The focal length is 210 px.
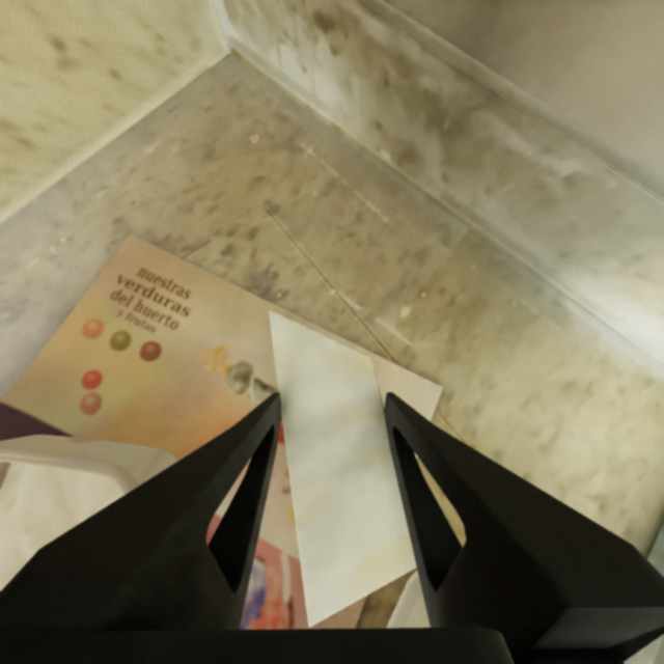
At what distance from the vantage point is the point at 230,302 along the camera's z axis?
174 millimetres

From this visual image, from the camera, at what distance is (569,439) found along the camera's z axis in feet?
0.553

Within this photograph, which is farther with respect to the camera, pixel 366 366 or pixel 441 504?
pixel 441 504

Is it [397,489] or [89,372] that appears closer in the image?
[397,489]

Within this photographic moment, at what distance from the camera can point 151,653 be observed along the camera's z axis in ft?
0.082

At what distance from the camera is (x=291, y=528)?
0.148m

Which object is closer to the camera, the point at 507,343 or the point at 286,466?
the point at 286,466

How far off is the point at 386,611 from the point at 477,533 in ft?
0.584

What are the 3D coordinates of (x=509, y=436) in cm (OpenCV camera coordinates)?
(14.0, 8.2, 16.7)

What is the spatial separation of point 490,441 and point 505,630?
161mm

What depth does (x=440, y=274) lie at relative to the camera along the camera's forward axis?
7.44 inches

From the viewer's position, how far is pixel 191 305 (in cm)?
17.2

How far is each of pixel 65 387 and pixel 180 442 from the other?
0.095 m

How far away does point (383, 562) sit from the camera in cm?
10.0

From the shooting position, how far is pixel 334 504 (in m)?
0.103

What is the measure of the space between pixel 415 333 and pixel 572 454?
15.3 cm

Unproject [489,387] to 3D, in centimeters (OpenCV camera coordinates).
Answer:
(12.8, 4.5, 17.3)
